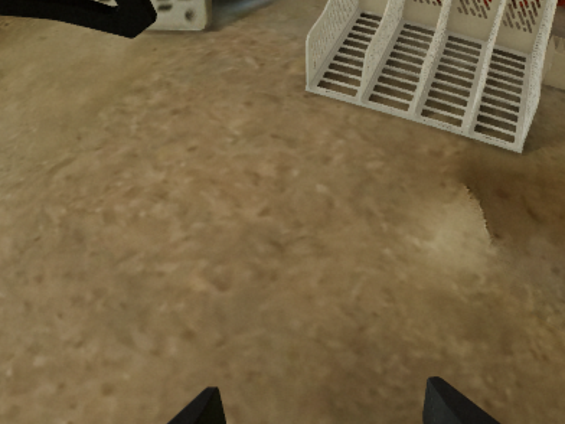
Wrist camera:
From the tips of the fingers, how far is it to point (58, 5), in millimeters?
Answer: Around 159mm, I'd say.
